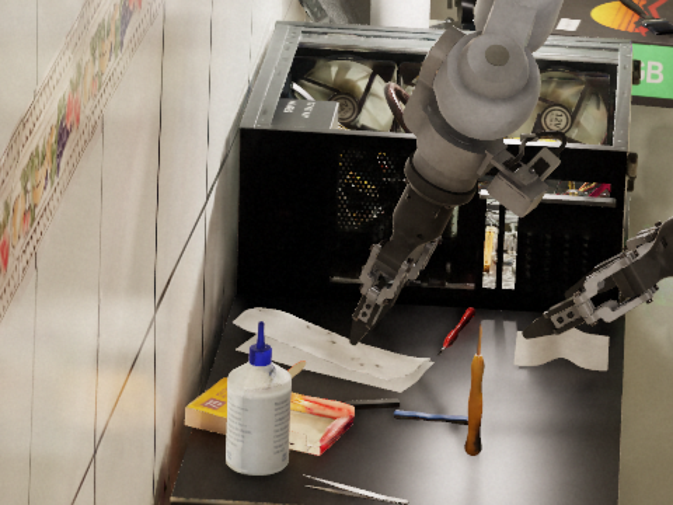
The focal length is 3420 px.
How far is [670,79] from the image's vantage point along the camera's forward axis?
12.956 feet

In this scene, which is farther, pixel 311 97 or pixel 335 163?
pixel 311 97

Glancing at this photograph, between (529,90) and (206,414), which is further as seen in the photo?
(206,414)

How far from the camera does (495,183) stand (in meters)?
3.092

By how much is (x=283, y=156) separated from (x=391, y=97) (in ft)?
0.769

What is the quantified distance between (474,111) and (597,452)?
1.427 feet

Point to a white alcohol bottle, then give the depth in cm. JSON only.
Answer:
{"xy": [260, 443], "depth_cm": 322.5}

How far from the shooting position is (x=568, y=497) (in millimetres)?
3215

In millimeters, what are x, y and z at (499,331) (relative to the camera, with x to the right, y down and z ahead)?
(171, 83, 3582)

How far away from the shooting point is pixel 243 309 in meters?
3.621

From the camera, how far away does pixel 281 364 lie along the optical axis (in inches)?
137.36

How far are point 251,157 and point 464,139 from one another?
539 millimetres

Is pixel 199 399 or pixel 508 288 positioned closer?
pixel 199 399

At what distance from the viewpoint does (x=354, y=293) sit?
11.953 feet

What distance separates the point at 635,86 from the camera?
12.995 ft

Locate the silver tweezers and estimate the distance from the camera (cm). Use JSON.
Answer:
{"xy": [355, 491], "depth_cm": 320.2}

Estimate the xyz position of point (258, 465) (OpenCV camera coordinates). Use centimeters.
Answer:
(-7.4, 20.1, 323.3)

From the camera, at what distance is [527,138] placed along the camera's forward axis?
315.3 centimetres

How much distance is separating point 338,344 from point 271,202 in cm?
21.0

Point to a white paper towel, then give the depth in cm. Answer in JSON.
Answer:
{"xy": [323, 354], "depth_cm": 345.8}
